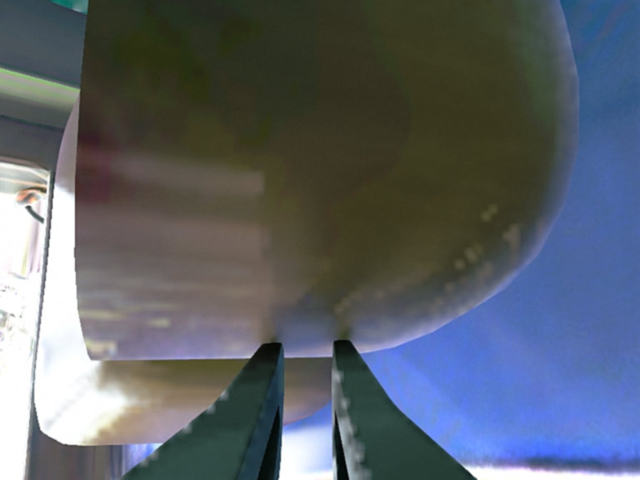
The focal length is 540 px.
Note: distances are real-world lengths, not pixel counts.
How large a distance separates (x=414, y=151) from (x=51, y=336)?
0.744 feet

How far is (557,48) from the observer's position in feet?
0.300

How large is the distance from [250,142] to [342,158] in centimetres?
1.3

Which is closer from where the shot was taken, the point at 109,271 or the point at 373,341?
the point at 109,271

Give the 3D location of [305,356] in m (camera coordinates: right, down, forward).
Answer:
(-0.004, 0.029, 0.133)

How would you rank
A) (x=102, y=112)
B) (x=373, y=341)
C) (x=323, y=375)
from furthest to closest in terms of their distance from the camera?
(x=323, y=375) > (x=373, y=341) > (x=102, y=112)

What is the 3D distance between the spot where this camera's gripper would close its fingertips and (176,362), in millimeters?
80

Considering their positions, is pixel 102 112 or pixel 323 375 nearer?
pixel 102 112

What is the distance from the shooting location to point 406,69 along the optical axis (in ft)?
0.250

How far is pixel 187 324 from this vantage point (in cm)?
9.0

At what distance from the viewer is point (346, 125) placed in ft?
0.238

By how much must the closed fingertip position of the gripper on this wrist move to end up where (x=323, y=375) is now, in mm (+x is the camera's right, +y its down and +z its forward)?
(4, 29, 99)

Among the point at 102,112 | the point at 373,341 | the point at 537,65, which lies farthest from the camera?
the point at 373,341

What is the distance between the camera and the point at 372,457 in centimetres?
6.6

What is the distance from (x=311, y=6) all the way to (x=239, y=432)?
5.8 cm

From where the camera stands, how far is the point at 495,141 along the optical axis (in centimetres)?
8.1

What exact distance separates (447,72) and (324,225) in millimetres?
29

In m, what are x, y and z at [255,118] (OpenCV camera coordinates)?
(-0.008, -0.015, 0.068)

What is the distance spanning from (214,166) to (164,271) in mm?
17

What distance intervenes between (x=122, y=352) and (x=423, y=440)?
6.4cm

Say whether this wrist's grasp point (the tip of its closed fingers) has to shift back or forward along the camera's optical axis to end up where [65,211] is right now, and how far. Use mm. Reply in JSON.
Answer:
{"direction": "forward", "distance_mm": 147}

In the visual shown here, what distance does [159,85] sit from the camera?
64 millimetres

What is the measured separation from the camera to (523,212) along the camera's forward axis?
87 mm

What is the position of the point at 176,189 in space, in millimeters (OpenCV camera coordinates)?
(-18, -6, 68)

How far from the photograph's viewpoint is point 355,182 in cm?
7.5

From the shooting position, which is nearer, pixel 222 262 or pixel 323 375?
pixel 222 262

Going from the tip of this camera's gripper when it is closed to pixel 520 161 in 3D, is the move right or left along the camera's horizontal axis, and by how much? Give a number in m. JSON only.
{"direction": "right", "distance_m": 0.034}
